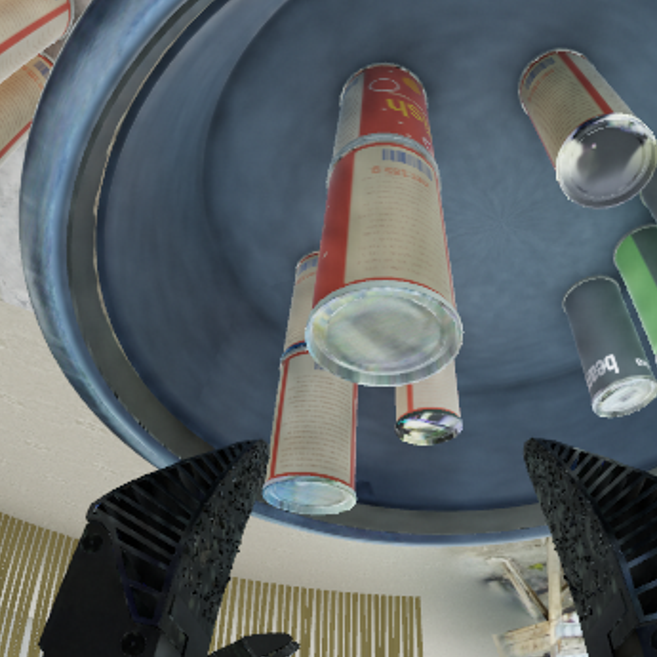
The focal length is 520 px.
Do we move right or left to line up with the surface at (629, 393)? Answer: Right
how far r the fingers from the small can at pixel (378, 187) Answer: 7.9 centimeters
How would the gripper need to translate, in its own coordinates, for its tips to touch the surface at (652, 459)? Answer: Right: 22.4 centimeters, down: 23.0 centimeters and forward: 15.8 centimeters
How far does the TCP still need to travel forward to reach the level of the surface at (629, 393)? Answer: 14.6 centimeters
